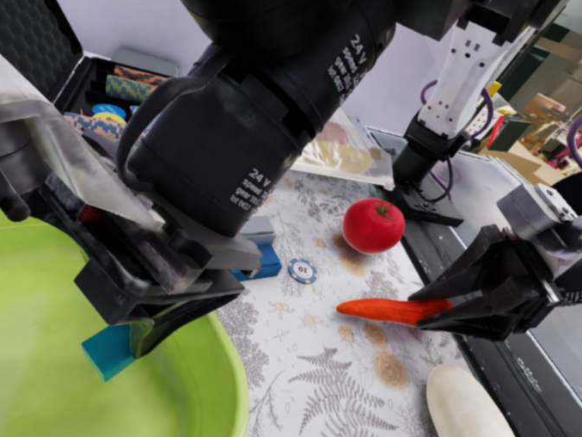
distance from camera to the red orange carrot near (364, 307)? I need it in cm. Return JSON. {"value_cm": 36.1}
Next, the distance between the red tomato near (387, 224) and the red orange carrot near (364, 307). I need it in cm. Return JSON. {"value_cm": 12.4}
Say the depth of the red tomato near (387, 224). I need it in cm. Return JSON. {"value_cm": 43.5}
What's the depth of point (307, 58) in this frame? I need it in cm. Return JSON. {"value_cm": 11.6}
